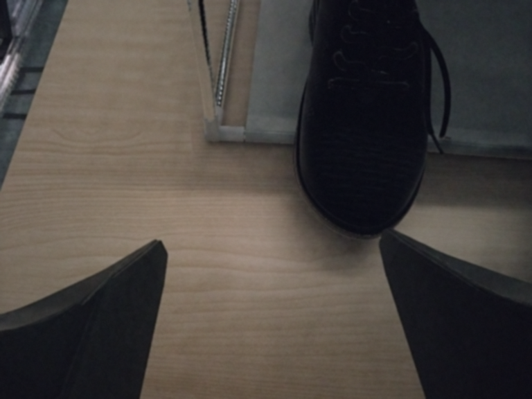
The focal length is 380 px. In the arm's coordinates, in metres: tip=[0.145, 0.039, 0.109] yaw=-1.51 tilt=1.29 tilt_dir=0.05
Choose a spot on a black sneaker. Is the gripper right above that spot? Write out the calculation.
Black sneaker: at (344, 115)
Where the gripper would land: (267, 295)
Offset right in the picture ≈ 0.053 m
Offset up in the picture ≈ 0.103 m
Picture right, in the arm's axes = (cos(yaw), sin(yaw)) = (cos(-1.51), sin(-1.51)) = (0.061, -0.998)
Picture up, in the arm's axes = (-sin(yaw), cos(yaw)) = (0.998, 0.061)
Move = offset right × picture right + offset up × picture up = 0.053 × (0.061, -0.998) + 0.103 × (0.998, 0.061) = (0.106, -0.047) m
New position = tip + move = (0.145, 0.039) + (0.106, -0.047) = (0.251, -0.008) m
Length of the move = √(0.106² + (-0.047)²) = 0.116 m
Lined up (within 0.02 m)? 0.116 ≥ 0.02, so no
